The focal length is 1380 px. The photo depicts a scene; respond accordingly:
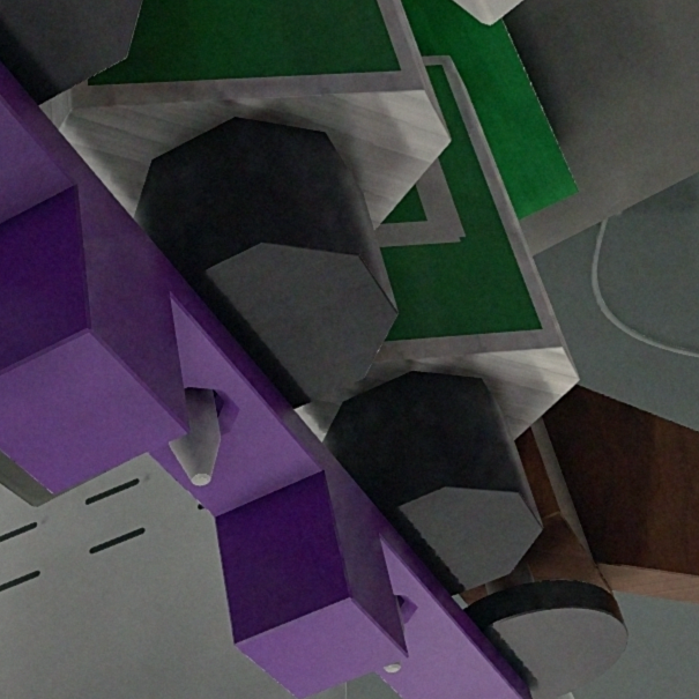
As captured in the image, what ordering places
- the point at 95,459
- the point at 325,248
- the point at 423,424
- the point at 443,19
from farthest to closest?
the point at 443,19, the point at 423,424, the point at 325,248, the point at 95,459

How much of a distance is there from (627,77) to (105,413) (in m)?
0.222

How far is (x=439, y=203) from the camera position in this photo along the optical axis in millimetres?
230

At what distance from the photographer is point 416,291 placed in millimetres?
215

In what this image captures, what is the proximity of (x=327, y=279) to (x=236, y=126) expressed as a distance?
0.023 meters

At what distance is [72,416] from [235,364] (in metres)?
0.032

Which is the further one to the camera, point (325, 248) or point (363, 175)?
point (363, 175)

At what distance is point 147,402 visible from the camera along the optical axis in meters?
0.129

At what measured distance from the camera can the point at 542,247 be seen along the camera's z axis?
35.7cm

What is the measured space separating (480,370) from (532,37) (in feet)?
0.402

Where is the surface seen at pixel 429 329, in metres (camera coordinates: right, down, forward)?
(0.012, -0.003, 0.210)

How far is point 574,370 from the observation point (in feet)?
0.705

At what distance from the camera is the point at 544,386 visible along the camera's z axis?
216mm

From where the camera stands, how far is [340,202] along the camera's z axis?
162mm

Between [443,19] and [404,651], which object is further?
[443,19]

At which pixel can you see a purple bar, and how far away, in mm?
(28, 336), 123 mm

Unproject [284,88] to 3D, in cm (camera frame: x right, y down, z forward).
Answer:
(-0.8, -3.1, 16.7)

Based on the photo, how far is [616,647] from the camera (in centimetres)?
23.6
